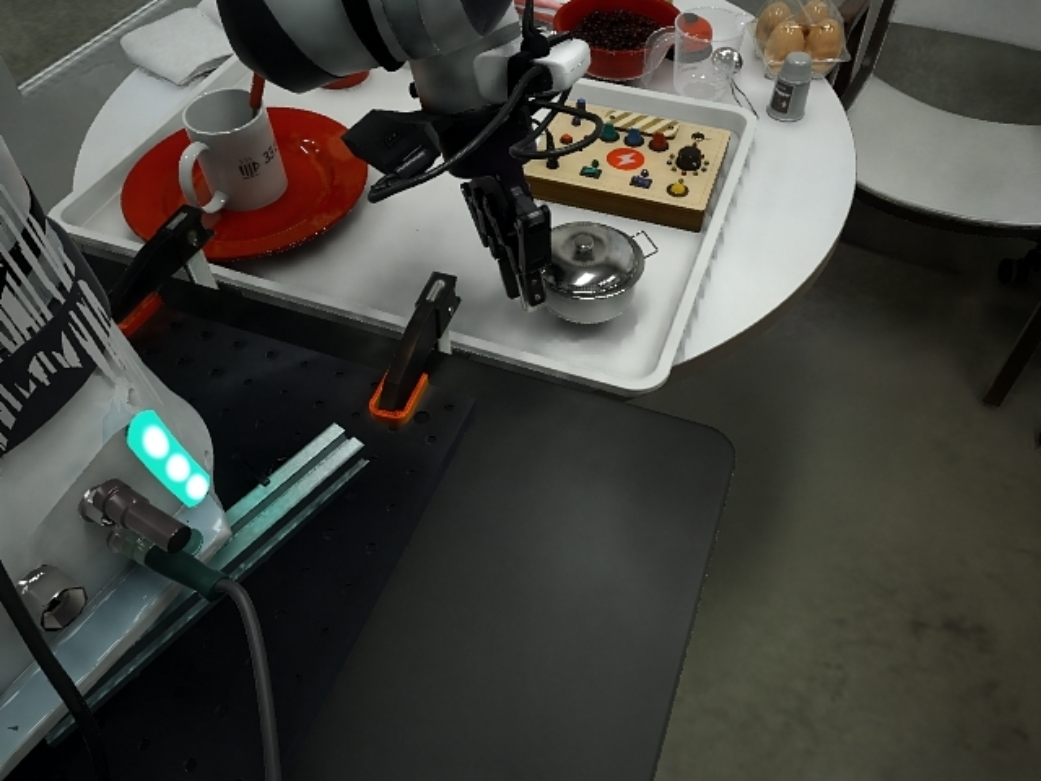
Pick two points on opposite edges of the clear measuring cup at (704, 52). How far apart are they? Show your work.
True size ≈ 10.7 cm
Opposite edges: (647, 38), (736, 60)
Size in the image = √((736 − 647)² + (60 − 38)²) = 92 px
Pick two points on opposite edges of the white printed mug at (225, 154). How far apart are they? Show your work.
True size ≈ 12.2 cm
Opposite edges: (207, 92), (242, 211)
Size in the image = √((242 − 207)² + (211 − 92)²) = 124 px
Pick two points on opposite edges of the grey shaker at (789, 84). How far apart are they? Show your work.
True size ≈ 7.6 cm
Opposite edges: (783, 121), (796, 52)
Size in the image = √((796 − 783)² + (121 − 52)²) = 70 px
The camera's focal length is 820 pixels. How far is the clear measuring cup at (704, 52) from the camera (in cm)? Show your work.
Depth = focal length × true size ÷ size in the image = 820 × 10.7 ÷ 92 = 95.4 cm
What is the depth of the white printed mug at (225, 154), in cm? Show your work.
Depth = focal length × true size ÷ size in the image = 820 × 12.2 ÷ 124 = 80.7 cm
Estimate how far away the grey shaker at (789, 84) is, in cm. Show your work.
Depth = focal length × true size ÷ size in the image = 820 × 7.6 ÷ 70 = 89.0 cm
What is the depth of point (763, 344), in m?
1.74
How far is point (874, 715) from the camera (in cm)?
124.9
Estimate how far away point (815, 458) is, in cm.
155.1
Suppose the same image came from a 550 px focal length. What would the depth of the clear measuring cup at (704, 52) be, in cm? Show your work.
Depth = focal length × true size ÷ size in the image = 550 × 10.7 ÷ 92 = 64.0 cm
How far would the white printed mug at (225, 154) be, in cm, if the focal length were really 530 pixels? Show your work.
Depth = focal length × true size ÷ size in the image = 530 × 12.2 ÷ 124 = 52.1 cm
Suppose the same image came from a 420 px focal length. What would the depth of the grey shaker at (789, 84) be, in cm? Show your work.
Depth = focal length × true size ÷ size in the image = 420 × 7.6 ÷ 70 = 45.6 cm
